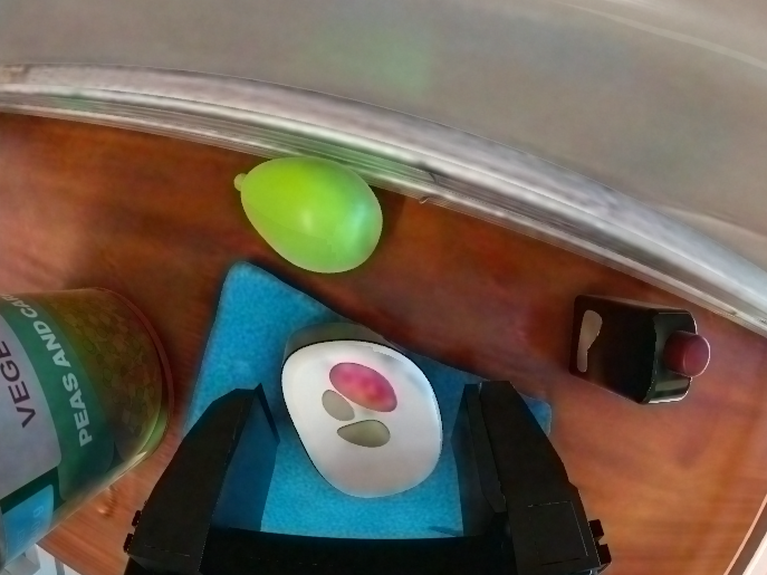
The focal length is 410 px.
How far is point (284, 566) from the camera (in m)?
0.06
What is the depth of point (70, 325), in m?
0.08
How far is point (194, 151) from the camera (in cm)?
11.7
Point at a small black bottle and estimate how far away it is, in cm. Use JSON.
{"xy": [634, 365], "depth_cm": 8.3}
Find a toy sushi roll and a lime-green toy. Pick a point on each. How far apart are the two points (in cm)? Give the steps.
Toy sushi roll: at (371, 387), depth: about 8.1 cm
Lime-green toy: at (318, 219), depth: about 8.7 cm
Offset in the image plane: about 3.7 cm
Depth offset = 8.7 - 8.1 = 0.6 cm
Distance = sqrt(offset in the image plane^2 + depth offset^2) = sqrt(3.7^2 + 0.6^2) = 3.7 cm
